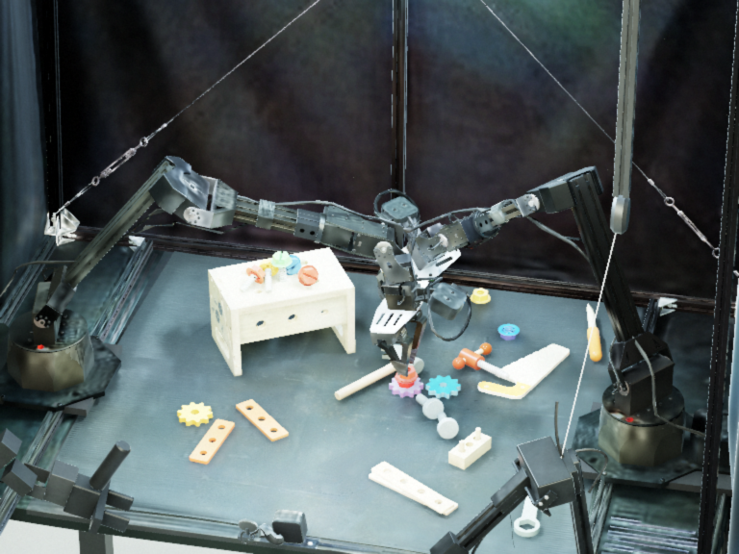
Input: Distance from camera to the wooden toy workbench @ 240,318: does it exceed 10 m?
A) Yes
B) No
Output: B
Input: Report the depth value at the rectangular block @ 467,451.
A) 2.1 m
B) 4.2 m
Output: B
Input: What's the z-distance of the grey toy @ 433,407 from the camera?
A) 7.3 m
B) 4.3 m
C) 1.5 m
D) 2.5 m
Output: B
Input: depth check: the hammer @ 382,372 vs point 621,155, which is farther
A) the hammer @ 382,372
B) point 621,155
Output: A
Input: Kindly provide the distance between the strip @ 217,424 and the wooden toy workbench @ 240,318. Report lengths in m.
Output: 0.2 m
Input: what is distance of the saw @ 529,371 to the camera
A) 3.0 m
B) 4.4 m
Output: B
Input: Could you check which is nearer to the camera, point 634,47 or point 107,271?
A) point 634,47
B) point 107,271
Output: A
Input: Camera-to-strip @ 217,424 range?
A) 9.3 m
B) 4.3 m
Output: B
